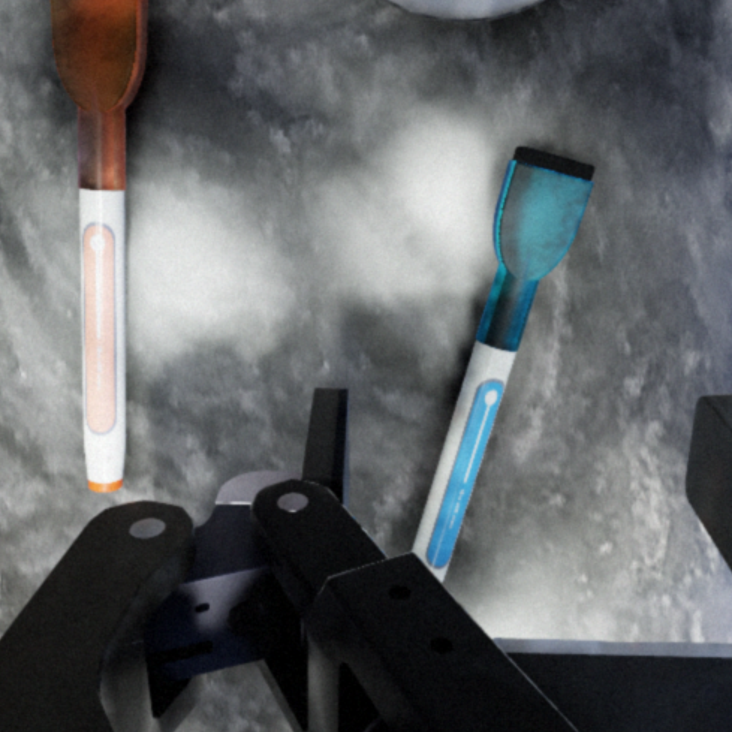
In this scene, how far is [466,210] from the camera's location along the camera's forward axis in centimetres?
20.7

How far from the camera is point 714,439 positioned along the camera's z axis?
0.152 meters

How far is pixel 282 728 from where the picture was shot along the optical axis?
9.38 inches

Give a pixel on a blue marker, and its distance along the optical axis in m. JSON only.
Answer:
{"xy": [466, 443], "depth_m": 0.209}

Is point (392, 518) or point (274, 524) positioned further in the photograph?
point (392, 518)

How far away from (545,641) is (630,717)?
13mm

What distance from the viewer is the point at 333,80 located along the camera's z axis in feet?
0.658

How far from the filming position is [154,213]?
207 mm

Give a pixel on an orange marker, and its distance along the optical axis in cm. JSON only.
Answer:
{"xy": [99, 437], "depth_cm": 20.9}

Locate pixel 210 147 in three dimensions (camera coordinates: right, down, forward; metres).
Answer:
(-0.037, -0.051, 0.204)

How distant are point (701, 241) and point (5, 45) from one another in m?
0.170

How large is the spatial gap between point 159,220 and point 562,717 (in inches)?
6.35

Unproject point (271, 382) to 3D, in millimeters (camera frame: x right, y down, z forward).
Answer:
(-24, 4, 217)

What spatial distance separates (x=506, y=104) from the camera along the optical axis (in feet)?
0.662

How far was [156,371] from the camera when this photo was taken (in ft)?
0.709

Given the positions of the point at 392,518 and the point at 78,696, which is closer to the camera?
the point at 78,696

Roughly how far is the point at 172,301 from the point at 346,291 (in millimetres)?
43

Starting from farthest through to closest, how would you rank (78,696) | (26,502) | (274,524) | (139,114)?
(26,502), (139,114), (274,524), (78,696)

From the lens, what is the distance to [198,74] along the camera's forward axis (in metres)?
0.200
